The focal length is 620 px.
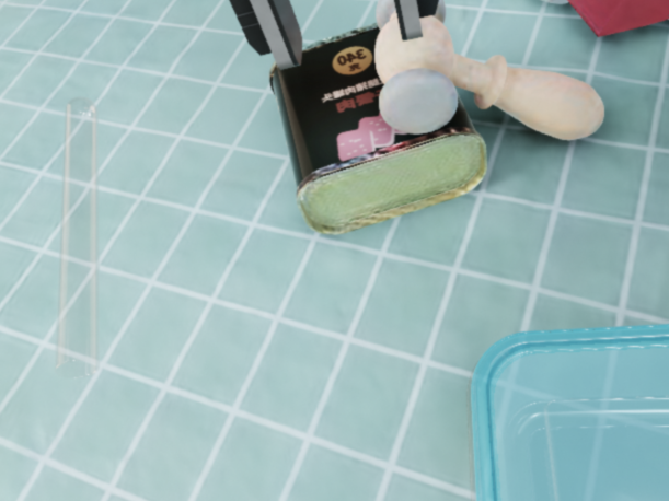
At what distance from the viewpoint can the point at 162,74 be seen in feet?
1.429

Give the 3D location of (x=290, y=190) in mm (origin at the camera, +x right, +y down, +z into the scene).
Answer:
(-24, -34, 357)

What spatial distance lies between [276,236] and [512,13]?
212 millimetres

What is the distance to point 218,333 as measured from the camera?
1.055 feet

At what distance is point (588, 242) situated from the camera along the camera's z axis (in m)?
0.295

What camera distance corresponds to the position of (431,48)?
0.886 ft

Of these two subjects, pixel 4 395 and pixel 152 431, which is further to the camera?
pixel 4 395

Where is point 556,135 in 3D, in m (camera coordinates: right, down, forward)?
(0.116, -0.060, 0.313)

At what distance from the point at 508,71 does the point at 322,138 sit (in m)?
0.097

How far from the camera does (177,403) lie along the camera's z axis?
30.8cm

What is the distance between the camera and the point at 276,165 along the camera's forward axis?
37.0 cm

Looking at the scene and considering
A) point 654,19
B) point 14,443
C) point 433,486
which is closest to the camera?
point 433,486

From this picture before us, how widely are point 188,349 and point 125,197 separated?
0.117 metres

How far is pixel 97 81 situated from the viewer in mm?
447

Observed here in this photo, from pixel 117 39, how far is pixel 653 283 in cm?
40.0

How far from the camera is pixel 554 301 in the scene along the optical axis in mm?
284

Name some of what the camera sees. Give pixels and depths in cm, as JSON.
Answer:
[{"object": "wooden toy hammer", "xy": [437, 70], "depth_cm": 27.3}, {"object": "clear glass tube", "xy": [81, 221], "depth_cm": 35.6}]

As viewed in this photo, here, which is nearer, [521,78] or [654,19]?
[521,78]
